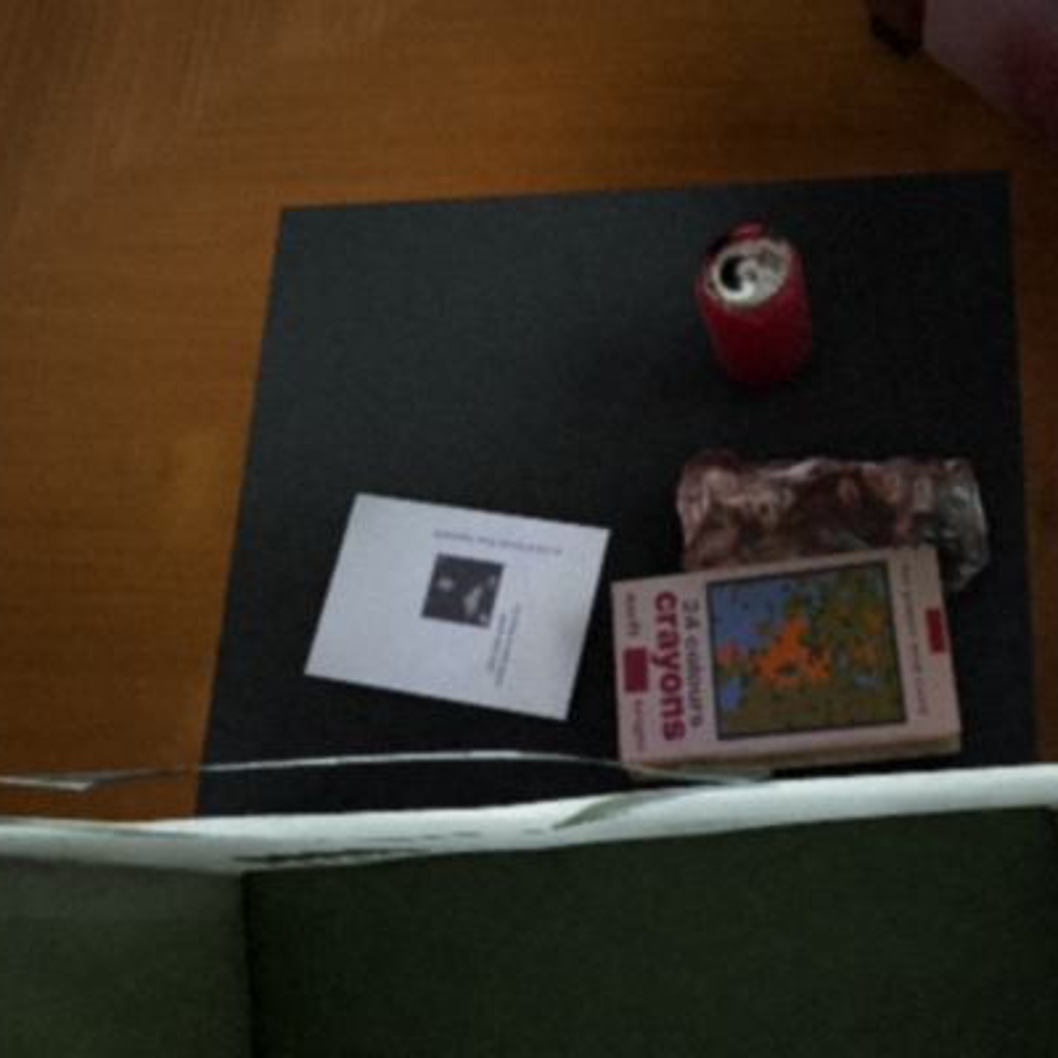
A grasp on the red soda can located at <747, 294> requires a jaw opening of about 6.6 cm.
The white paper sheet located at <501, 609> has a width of 13.1 cm.
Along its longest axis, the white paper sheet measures 18.5 cm.
